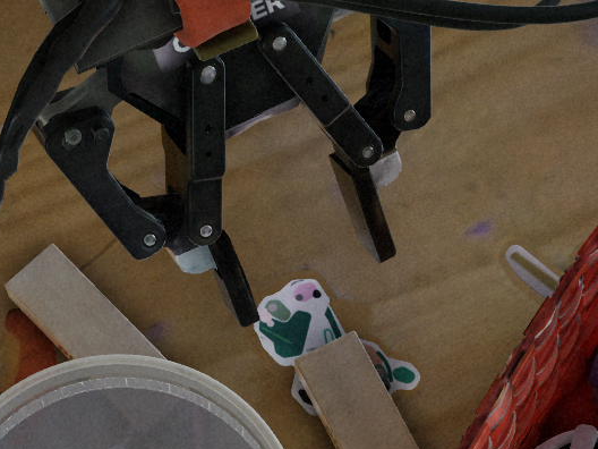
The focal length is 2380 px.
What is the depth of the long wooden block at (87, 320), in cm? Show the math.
Physical size ≈ 2.6 cm
Edges: (59, 349), (108, 300)
Size in pixels = √((108 - 59)² + (349 - 300)²) = 69 px
Distance = focal length × physical size / size in pixels = 2380 × 2.6 / 69 = 89.7 cm
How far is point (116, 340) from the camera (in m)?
0.882
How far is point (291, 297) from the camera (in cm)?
90.0
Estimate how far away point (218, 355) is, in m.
0.894
